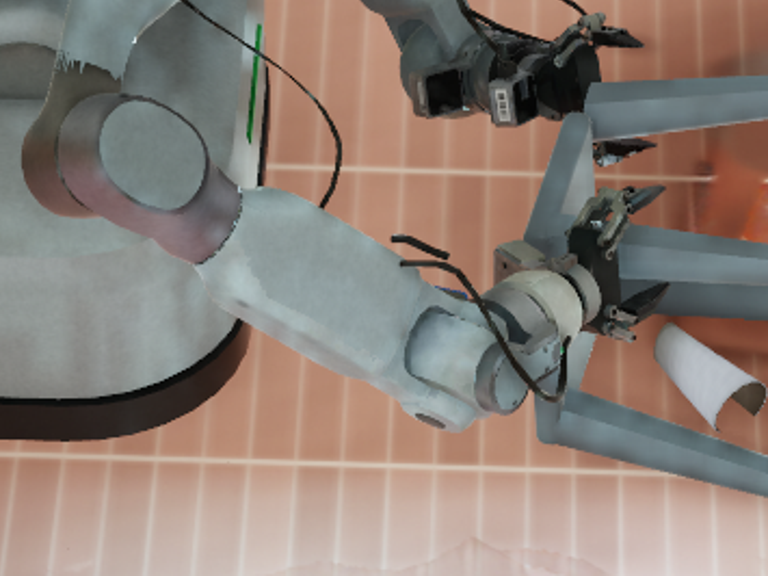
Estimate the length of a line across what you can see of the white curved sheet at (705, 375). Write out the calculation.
Actual span ~ 4.7 cm
Endpoints: (689, 400), (720, 355)
Span in pixels = sqrt((720 - 689)**2 + (400 - 355)**2) = 55 px
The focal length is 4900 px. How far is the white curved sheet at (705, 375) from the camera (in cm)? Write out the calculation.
Distance = focal length * actual span / span in pixels = 4900 * 4.7 / 55 = 418.7 cm
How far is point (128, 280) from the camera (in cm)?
407.0
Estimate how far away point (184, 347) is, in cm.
414.7
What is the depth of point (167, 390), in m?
4.153
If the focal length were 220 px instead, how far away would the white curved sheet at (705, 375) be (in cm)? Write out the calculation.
Distance = focal length * actual span / span in pixels = 220 * 4.7 / 55 = 18.8 cm
